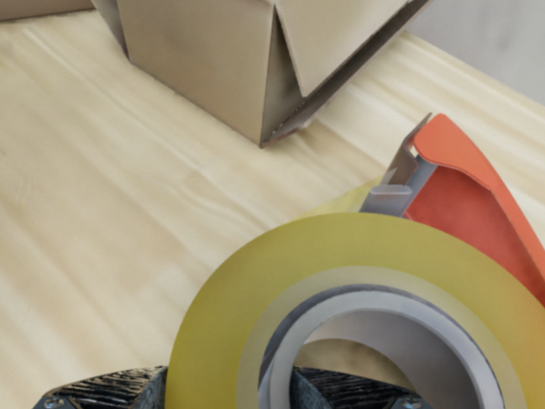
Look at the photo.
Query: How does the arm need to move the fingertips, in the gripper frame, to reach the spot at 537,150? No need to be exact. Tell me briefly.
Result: 19 centimetres to the right, 10 centimetres up and 13 centimetres forward.
